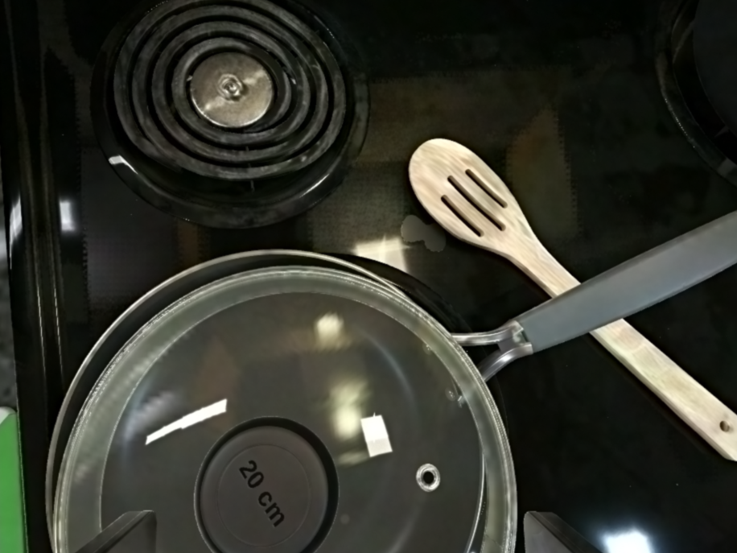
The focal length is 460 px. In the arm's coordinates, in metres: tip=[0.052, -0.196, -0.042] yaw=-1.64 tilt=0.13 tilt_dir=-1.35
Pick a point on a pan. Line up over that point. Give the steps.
Pan: pixel (549, 323)
Going straight down, the gripper lands at: (324, 481)
Offset right in the picture ≈ 0.117 m
Offset up in the picture ≈ 0.059 m
Picture right, in the arm's axes = (cos(yaw), sin(yaw)) = (cos(-1.64), sin(-1.64)) = (-0.069, -0.998)
Picture up, in the arm's axes = (-sin(yaw), cos(yaw)) = (0.998, -0.069)
Move = offset right × picture right + offset up × picture up = 0.117 × (-0.069, -0.998) + 0.059 × (0.998, -0.069) = (0.051, -0.121) m
Goal = tip + move = (0.052, -0.196) + (0.051, -0.121) = (0.103, -0.317) m
Distance to move = √(0.051² + (-0.121)²) = 0.131 m
Already lined up (within 0.02 m)? 0.131 ≥ 0.02, so no
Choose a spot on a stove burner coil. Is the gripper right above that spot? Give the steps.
Stove burner coil: pixel (226, 99)
Going straight down, the gripper lands at: (324, 481)
Offset right in the picture ≈ -0.057 m
Offset up in the picture ≈ 0.209 m
Picture right, in the arm's axes = (cos(yaw), sin(yaw)) = (cos(-1.64), sin(-1.64)) = (-0.069, -0.998)
Picture up, in the arm's axes = (-sin(yaw), cos(yaw)) = (0.998, -0.069)
Move = offset right × picture right + offset up × picture up = -0.057 × (-0.069, -0.998) + 0.209 × (0.998, -0.069) = (0.213, 0.042) m
Goal = tip + move = (0.052, -0.196) + (0.213, 0.042) = (0.265, -0.154) m
Distance to move = √(0.213² + 0.042²) = 0.217 m
Lined up (within 0.02 m)? 0.217 ≥ 0.02, so no
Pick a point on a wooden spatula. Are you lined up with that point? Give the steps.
Wooden spatula: pixel (515, 245)
Going straight down, the gripper lands at: (324, 481)
Offset right in the picture ≈ 0.137 m
Offset up in the picture ≈ 0.118 m
Picture right, in the arm's axes = (cos(yaw), sin(yaw)) = (cos(-1.64), sin(-1.64)) = (-0.069, -0.998)
Picture up, in the arm's axes = (-sin(yaw), cos(yaw)) = (0.998, -0.069)
Move = offset right × picture right + offset up × picture up = 0.137 × (-0.069, -0.998) + 0.118 × (0.998, -0.069) = (0.108, -0.145) m
Goal = tip + move = (0.052, -0.196) + (0.108, -0.145) = (0.160, -0.341) m
Distance to move = √(0.108² + (-0.145)²) = 0.181 m
Lined up (within 0.02 m)? 0.181 ≥ 0.02, so no
